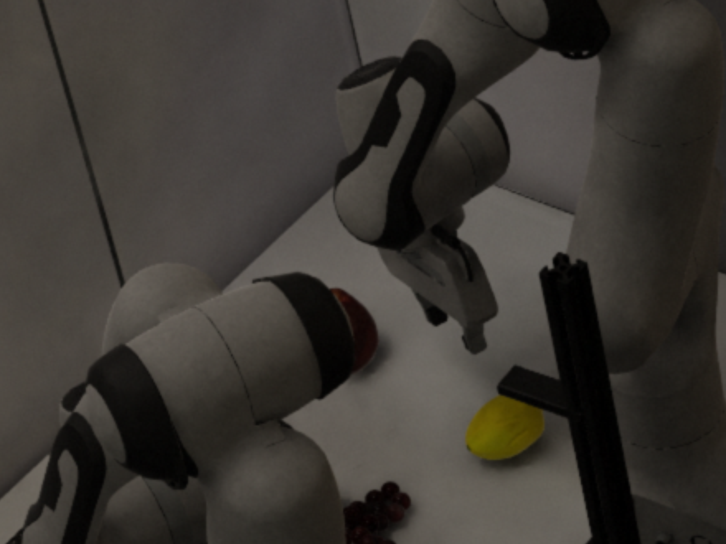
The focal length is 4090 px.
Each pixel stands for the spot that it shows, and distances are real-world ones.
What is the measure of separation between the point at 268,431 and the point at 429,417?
38.60 inches

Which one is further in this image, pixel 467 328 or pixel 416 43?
pixel 467 328

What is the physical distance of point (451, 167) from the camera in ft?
12.462

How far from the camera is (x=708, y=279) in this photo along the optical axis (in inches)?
147.29

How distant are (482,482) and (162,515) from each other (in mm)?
616

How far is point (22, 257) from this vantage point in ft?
13.419

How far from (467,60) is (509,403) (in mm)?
522

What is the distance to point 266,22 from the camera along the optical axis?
427.6 cm

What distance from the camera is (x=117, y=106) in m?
4.123

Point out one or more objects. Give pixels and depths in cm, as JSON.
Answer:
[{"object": "yellow lemon", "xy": [504, 417], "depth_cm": 404.5}]

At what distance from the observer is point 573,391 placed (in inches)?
135.37

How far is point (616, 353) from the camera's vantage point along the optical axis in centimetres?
362.2

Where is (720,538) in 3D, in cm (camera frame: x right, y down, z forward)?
(33.4, 24.9, 382.2)

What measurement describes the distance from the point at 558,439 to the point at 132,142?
529 mm

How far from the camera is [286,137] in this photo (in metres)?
4.367

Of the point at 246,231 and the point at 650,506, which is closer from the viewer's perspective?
the point at 650,506

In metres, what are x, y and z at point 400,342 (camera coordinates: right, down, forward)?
(0.039, 0.073, 4.241)
